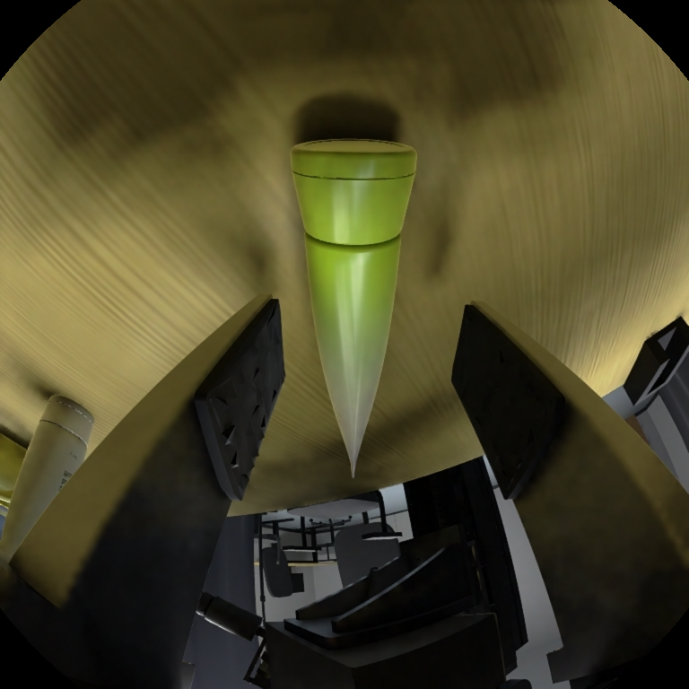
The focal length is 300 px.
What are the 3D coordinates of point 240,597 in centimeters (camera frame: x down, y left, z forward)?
(125.5, 51.5, 104.8)

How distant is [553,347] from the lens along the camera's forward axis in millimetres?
136

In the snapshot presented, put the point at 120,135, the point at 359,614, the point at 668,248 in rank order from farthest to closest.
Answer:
the point at 359,614, the point at 668,248, the point at 120,135

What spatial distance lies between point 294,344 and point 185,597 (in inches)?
3.73

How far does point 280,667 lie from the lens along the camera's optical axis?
0.718ft

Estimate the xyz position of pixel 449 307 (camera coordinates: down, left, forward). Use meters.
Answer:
(-0.014, -0.039, 0.108)

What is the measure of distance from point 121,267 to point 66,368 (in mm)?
86

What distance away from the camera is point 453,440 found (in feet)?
0.680

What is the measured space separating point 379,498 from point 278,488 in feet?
4.408

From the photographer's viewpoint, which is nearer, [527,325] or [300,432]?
[527,325]

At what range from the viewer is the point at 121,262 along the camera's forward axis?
77 mm

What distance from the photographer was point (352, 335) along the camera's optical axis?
0.074 m

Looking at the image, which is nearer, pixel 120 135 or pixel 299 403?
pixel 120 135

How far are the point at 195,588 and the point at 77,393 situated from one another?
6.53 inches

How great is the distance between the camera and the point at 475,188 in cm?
7.4

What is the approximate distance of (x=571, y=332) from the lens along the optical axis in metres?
0.128

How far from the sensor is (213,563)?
1.041m

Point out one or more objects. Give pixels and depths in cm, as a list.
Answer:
- green-white tube [351, 349]: 7.7 cm
